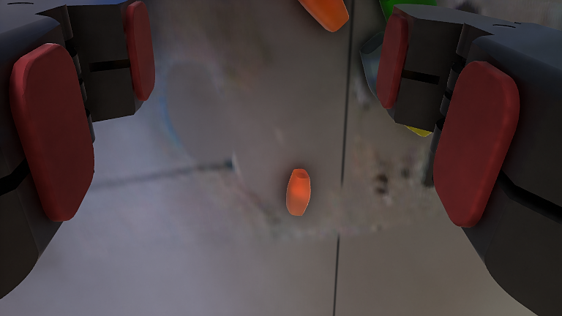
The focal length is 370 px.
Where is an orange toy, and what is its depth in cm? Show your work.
Position in the image: (294, 202)
Edges: (298, 169), (298, 215)
Span in pixels = 215 - 169 = 46 px
Real span ≈ 3.1 cm
Depth = focal length · real span / span in pixels = 370 · 3.1 / 46 = 24.9 cm
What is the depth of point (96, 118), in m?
0.127
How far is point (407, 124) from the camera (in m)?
0.138
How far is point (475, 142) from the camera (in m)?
0.076
